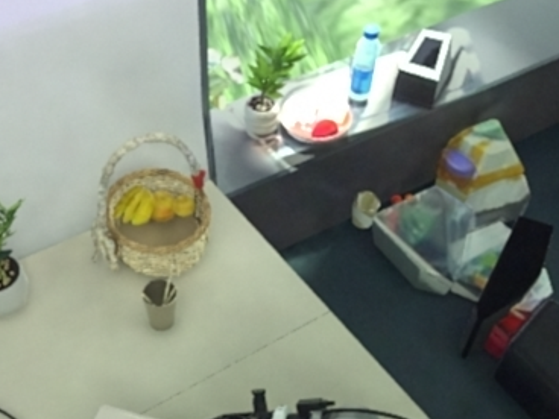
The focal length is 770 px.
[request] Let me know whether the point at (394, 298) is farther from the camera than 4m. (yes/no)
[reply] No
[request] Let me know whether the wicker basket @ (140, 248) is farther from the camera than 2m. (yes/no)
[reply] No
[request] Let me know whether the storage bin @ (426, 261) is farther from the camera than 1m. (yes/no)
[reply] Yes
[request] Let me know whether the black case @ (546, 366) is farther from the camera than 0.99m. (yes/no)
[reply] Yes
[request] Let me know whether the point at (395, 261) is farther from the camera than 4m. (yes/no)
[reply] No
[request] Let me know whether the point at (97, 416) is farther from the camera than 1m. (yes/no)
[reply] No
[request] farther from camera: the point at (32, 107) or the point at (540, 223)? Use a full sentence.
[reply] For the point at (32, 107) versus the point at (540, 223), the deeper object is the point at (540, 223).
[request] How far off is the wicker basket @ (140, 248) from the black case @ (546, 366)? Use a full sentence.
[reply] The distance from the black case @ (546, 366) to the wicker basket @ (140, 248) is 1.16m.
